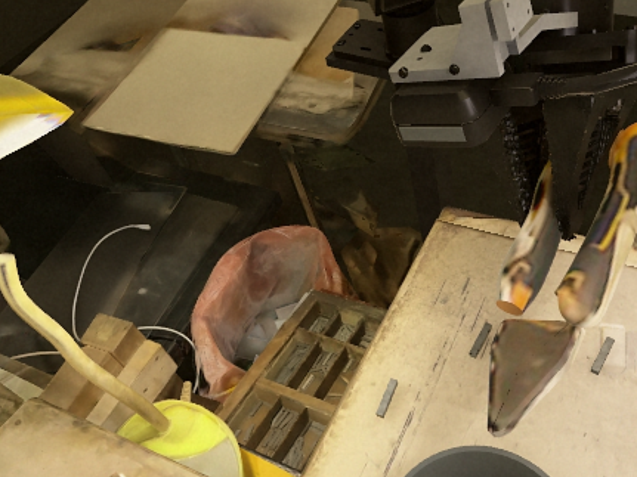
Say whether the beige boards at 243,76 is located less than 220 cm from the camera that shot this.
Yes
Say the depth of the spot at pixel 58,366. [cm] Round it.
93 cm
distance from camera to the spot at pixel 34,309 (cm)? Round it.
45 cm
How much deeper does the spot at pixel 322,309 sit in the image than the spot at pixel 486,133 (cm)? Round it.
63 cm
